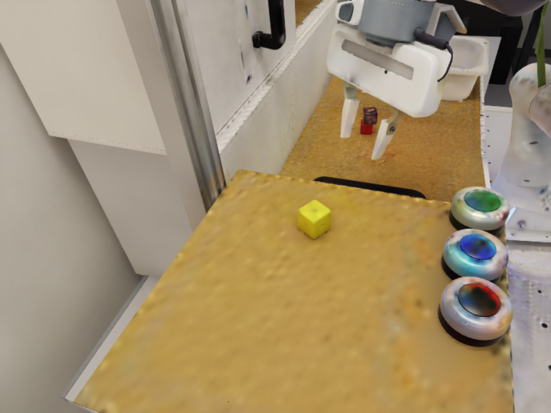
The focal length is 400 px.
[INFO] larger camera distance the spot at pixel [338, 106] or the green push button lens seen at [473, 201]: the spot at pixel [338, 106]
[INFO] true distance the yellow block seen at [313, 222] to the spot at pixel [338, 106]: 79 cm
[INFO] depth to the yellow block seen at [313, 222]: 55 cm
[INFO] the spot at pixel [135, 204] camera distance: 88 cm
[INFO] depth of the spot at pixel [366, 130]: 111 cm
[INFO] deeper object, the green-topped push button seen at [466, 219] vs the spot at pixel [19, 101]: the spot at pixel [19, 101]
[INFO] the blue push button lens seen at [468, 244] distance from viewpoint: 49 cm
